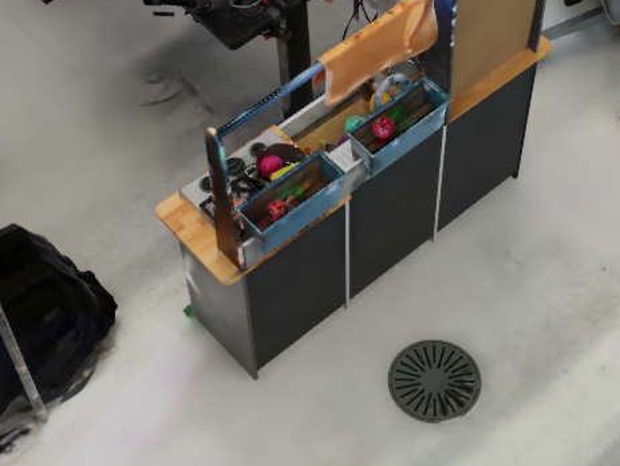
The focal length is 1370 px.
Operator: How much distance separates the camera from the orange towel at pixel (340, 66)?
Robot: about 302 cm
Operator: How much more remote from the camera is the spot at (611, 60) than the spot at (451, 366)?
Robot: about 57 cm
Operator: Given the spot at (178, 68) and the spot at (239, 292), return the one closer to the camera.
Robot: the spot at (239, 292)
Operator: How far off is the teal bin at pixel (422, 95) from whoever took this picture?
Robot: about 343 cm
Operator: Please report the distance between the lens and the spot at (194, 410).
Robot: about 374 cm
Operator: Estimate the distance between the camera and the spot at (7, 24).
Robot: about 453 cm
